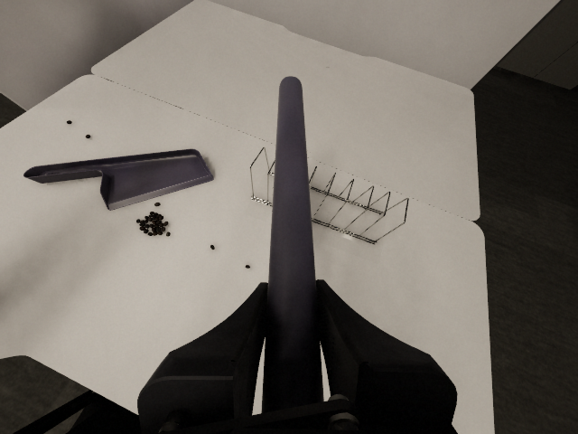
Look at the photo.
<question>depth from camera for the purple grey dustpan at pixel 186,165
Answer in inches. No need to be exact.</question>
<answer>It's about 17 inches away.</answer>
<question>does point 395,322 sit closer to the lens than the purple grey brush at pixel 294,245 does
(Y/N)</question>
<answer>N.</answer>
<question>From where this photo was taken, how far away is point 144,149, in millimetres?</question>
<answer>About 435 millimetres from the camera.</answer>
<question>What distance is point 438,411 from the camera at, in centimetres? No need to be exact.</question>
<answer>Roughly 4 centimetres from the viewpoint.</answer>
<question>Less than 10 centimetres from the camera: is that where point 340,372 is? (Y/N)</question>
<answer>Y.</answer>
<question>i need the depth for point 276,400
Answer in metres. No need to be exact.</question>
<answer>The depth is 0.07 metres.</answer>
